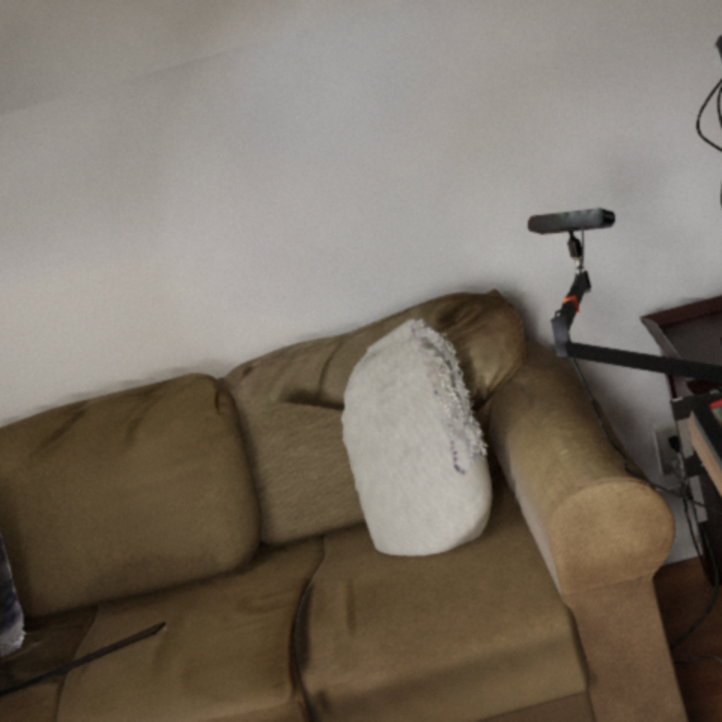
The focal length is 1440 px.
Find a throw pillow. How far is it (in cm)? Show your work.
Pixel: (388, 445)
Edges: (386, 335), (444, 551)
Size in pixels = sqrt((444 - 386)^2 + (551 - 335)^2) = 224 px
Actual size: about 45.5 cm
Depth = focal length * actual size / size in pixels = 1440 * 45.5 / 224 = 292.5 cm
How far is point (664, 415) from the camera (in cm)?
344.3
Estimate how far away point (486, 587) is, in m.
2.658
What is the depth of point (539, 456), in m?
2.650
